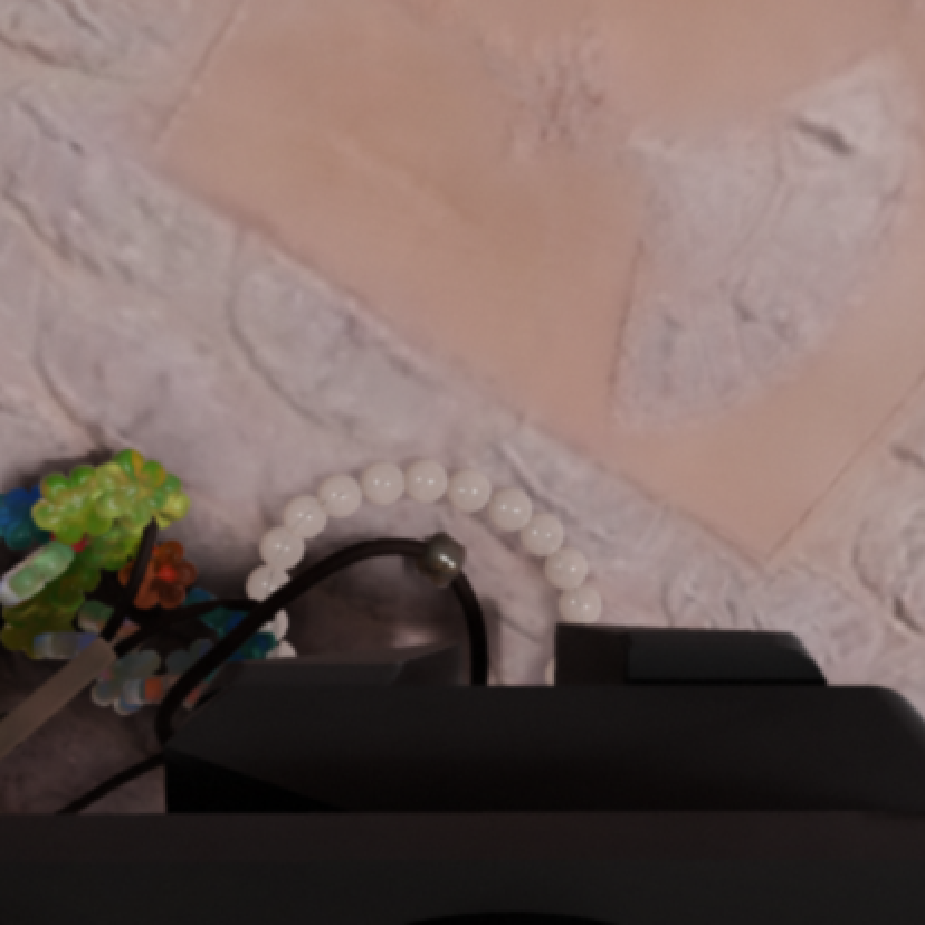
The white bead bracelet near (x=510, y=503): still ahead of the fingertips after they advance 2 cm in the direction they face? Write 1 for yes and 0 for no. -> 0
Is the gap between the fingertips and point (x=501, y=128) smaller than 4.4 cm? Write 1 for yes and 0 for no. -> 0
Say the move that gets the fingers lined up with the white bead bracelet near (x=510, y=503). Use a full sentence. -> Aligning the claw with the white bead bracelet near (x=510, y=503) in the gripper's own frame takes 0.0 cm to the right and 2.8 cm up.
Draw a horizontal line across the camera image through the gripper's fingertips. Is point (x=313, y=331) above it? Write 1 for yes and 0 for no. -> 1.
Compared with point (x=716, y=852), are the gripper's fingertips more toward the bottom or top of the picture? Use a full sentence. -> The gripper's fingertips are nearer the top of the picture than point (x=716, y=852).
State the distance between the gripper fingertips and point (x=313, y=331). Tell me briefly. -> Straight-line range from the fingertips to point (x=313, y=331): 6.9 cm.
